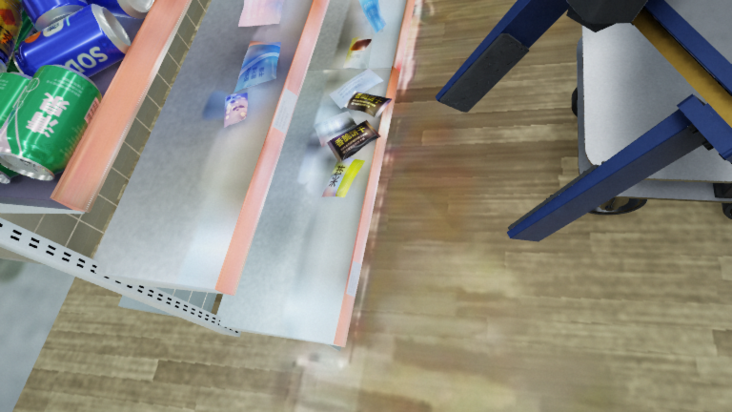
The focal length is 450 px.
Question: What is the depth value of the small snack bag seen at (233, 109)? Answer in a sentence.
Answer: Along the camera's viewing axis, the small snack bag seen at (233, 109) is 92.7 centimeters out.

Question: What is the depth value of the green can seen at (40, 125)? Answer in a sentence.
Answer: Along the camera's viewing axis, the green can seen at (40, 125) is 45.7 centimeters out.

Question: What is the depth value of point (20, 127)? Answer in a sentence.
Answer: Along the camera's viewing axis, point (20, 127) is 45.0 centimeters out.

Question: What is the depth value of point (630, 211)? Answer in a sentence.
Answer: Along the camera's viewing axis, point (630, 211) is 122.0 centimeters out.

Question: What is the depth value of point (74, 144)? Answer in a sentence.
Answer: Along the camera's viewing axis, point (74, 144) is 48.9 centimeters out.

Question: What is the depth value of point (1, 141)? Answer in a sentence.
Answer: Along the camera's viewing axis, point (1, 141) is 44.7 centimeters out.

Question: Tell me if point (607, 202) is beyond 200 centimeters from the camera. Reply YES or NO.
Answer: NO

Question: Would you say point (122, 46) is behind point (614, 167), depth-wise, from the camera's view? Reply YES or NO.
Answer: YES

